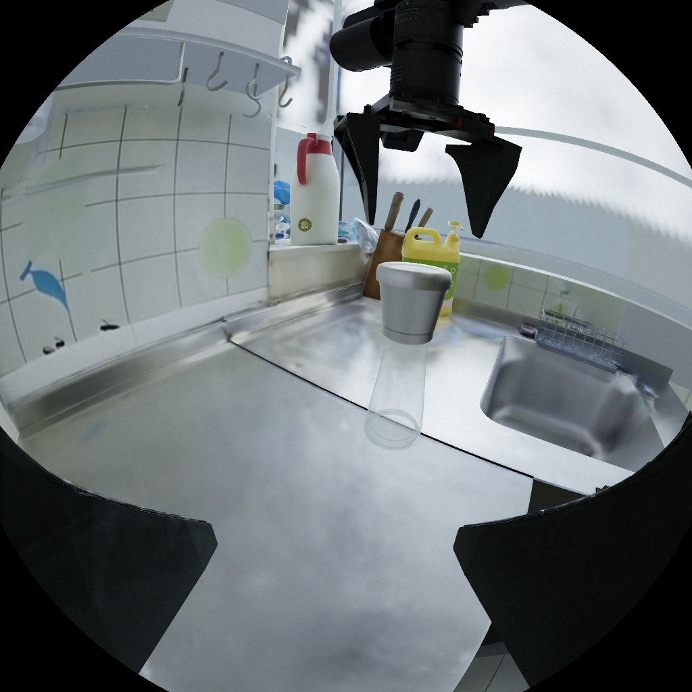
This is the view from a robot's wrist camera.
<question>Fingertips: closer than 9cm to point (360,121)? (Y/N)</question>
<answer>N.</answer>
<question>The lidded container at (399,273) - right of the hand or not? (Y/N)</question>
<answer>Y.</answer>
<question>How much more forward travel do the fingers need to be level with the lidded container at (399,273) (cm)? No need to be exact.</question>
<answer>Close to 13cm.</answer>
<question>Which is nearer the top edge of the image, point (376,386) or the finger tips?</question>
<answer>Point (376,386) is closer to the top edge than the finger tips.</answer>
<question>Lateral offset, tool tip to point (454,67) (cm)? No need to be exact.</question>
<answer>About 9cm to the right.</answer>
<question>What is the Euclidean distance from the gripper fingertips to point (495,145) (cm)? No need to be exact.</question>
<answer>It's 25cm.</answer>
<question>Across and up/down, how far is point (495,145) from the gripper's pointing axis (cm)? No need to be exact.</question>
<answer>You'd move 12cm to the right and 21cm up.</answer>
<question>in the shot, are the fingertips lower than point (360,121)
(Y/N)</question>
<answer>Y.</answer>
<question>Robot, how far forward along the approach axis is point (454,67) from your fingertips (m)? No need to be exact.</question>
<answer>I'd say 0.05m.</answer>
